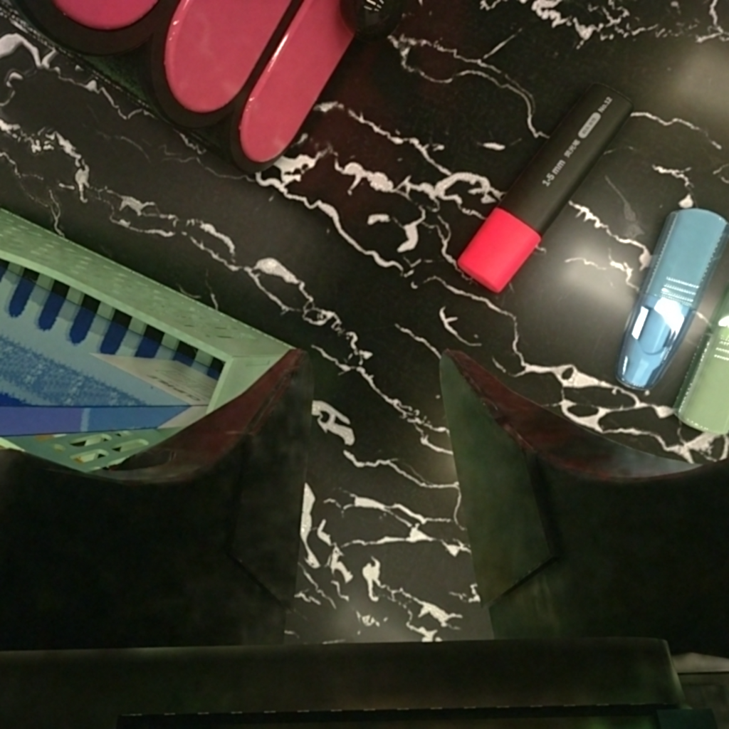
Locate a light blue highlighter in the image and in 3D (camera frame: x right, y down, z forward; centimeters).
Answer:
(702, 232), at (15.3, -6.0, 24.6)

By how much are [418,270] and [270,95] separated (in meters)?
0.111

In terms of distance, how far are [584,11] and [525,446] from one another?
275mm

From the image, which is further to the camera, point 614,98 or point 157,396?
point 614,98

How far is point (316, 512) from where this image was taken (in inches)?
12.07

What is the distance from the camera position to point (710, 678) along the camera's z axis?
0.230 ft

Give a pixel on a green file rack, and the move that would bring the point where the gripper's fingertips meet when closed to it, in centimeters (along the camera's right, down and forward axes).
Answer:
[17,243], offset (-17.2, -5.4, 12.2)

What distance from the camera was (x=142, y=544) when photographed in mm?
52

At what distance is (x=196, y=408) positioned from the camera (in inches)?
8.68

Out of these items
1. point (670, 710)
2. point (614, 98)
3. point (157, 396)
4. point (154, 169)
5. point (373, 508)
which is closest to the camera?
point (670, 710)

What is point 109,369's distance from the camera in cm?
21.3

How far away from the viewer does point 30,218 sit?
0.345 meters

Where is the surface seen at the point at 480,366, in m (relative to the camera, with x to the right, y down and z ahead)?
(0.027, 0.001, 0.127)

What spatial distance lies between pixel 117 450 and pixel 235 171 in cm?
18.3

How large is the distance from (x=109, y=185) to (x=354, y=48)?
0.166 metres

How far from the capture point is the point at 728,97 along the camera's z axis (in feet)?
0.831

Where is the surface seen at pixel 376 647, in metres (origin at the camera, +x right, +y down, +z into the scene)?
(0.001, 0.015, 0.028)

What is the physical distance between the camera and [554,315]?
274 millimetres
